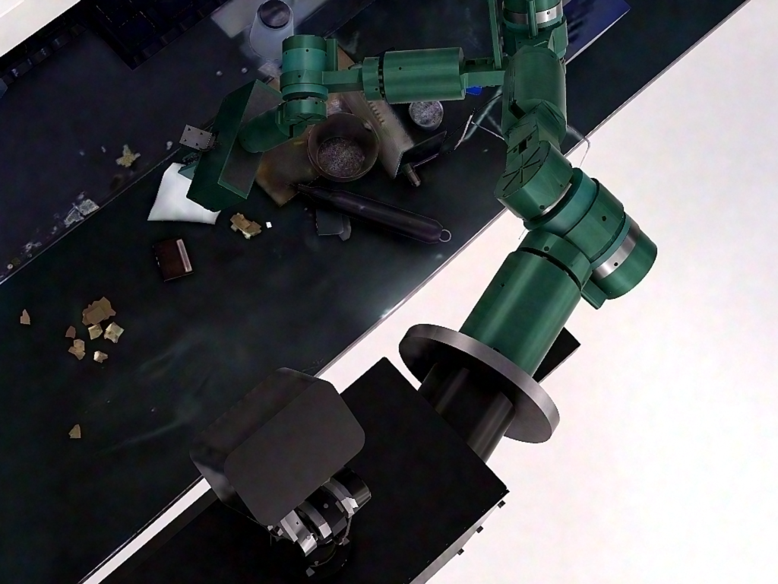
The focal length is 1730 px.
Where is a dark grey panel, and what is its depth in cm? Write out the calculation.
Position in the image: (327, 226)
Edges: (317, 224), (350, 224)
Apparent size = 350 - 317 = 33 px
True size ≈ 4.5 cm
Distance from the camera = focal length × true size / apparent size = 1730 × 4.5 / 33 = 235.9 cm
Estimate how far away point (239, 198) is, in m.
2.121
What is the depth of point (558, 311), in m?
1.629
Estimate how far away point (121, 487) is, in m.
2.167
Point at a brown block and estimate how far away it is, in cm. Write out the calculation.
Position in the image: (170, 257)
Edges: (167, 240), (179, 278)
Apparent size = √((179 - 167)² + (278 - 240)²) = 40 px
True size ≈ 5.4 cm
Distance from the camera = focal length × true size / apparent size = 1730 × 5.4 / 40 = 233.6 cm
